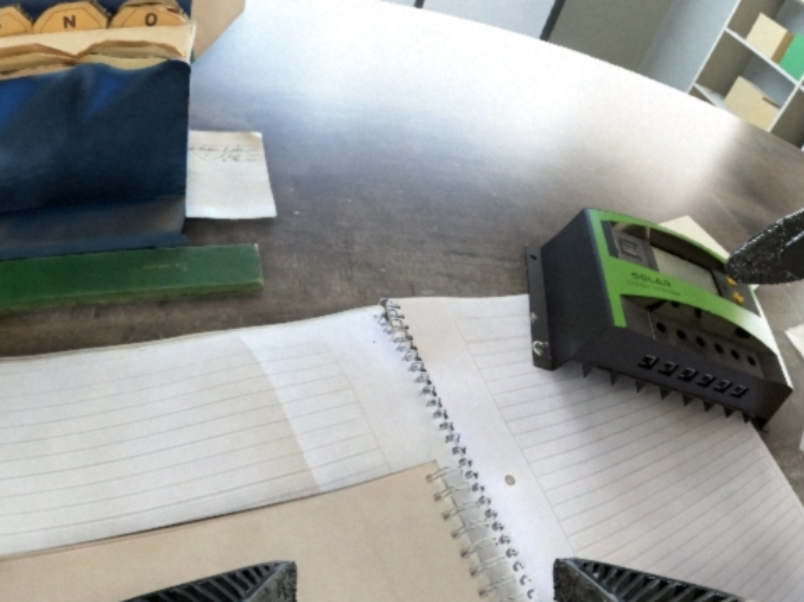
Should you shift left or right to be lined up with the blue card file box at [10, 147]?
left
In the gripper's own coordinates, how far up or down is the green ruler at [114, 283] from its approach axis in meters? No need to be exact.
0.07 meters up
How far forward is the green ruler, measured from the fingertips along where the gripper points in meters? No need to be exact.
0.13 meters
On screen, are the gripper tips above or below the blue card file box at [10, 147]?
below
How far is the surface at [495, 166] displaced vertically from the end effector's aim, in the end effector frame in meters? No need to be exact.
0.17 meters up
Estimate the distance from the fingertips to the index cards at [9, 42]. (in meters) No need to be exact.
0.35 meters
